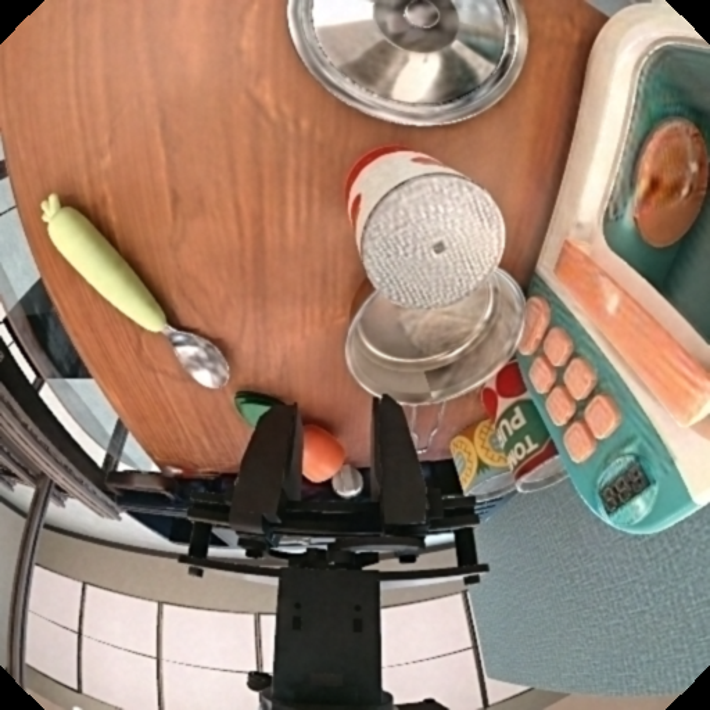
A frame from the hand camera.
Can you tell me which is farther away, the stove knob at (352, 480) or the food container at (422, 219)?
stove knob
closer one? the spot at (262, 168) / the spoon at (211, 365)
spot at (262, 168)
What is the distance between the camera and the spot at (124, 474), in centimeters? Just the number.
24.8
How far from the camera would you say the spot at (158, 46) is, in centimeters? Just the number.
6.9
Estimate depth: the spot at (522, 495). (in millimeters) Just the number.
332
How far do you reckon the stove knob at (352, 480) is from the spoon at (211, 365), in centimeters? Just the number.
16.8
